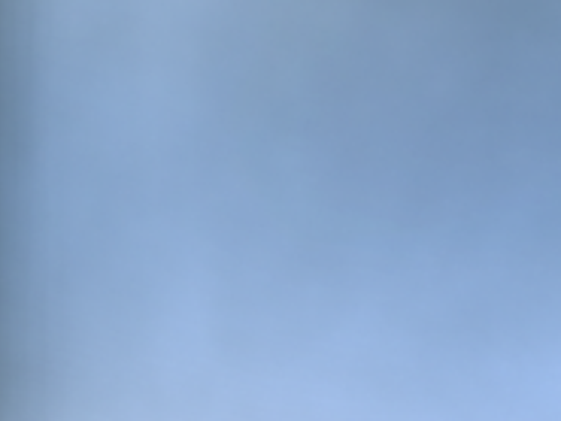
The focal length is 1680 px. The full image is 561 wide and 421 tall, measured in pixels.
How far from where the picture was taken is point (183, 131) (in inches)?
6.87

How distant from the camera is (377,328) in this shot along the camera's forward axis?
0.189m

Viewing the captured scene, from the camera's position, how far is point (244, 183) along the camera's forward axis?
0.585 ft

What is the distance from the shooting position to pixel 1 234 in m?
0.181

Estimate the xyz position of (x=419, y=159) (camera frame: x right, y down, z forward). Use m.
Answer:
(0.014, -0.005, 0.177)

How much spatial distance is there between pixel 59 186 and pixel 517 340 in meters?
0.054

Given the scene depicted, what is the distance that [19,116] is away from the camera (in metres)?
0.173

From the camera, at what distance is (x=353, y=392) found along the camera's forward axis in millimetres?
194

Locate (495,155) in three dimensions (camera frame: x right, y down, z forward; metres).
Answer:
(0.022, -0.006, 0.177)

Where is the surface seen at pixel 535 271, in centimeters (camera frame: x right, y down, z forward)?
(2.7, 0.7, 18.5)

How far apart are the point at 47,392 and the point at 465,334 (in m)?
0.048

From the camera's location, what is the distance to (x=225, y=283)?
0.608ft

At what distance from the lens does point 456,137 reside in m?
0.176

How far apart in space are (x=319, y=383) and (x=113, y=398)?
0.024 metres

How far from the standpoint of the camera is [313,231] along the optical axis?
0.182 metres
